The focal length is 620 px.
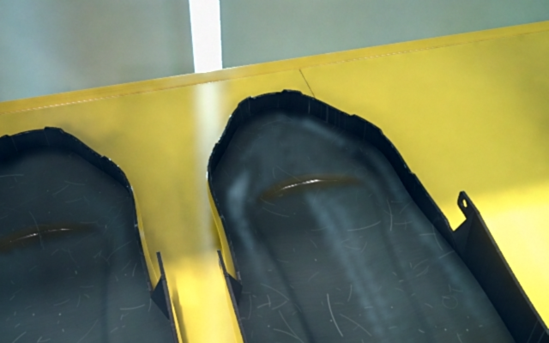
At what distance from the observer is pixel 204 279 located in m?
0.366

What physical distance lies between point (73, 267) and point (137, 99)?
6.58 inches

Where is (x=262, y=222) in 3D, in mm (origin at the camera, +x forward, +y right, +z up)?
(389, -8, -32)

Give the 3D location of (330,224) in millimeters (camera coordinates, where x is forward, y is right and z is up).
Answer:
(393, 35, -33)

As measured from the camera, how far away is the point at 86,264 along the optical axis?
36.2 cm

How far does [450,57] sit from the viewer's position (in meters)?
0.538

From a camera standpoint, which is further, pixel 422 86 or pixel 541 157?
pixel 422 86

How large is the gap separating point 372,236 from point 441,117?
0.473 ft

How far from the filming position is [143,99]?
0.486 meters

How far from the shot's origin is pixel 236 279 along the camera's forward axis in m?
0.328

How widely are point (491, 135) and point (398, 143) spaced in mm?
73

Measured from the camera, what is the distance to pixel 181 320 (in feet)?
1.134

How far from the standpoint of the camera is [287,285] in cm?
35.4

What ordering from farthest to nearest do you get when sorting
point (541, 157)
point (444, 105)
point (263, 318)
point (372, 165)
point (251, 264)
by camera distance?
point (444, 105), point (541, 157), point (372, 165), point (251, 264), point (263, 318)

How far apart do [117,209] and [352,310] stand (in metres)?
0.155

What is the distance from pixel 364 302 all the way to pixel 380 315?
1.2 centimetres

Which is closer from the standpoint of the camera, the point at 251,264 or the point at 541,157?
the point at 251,264

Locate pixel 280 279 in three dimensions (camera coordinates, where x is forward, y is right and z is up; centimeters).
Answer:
(35.4, 0.4, -6.2)

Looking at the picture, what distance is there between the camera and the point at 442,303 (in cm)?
34.2

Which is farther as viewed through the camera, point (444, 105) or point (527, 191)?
point (444, 105)

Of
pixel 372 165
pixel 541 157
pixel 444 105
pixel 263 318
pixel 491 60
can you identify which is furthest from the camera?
pixel 491 60

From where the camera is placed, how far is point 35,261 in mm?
368

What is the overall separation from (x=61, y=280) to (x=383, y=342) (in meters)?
0.184
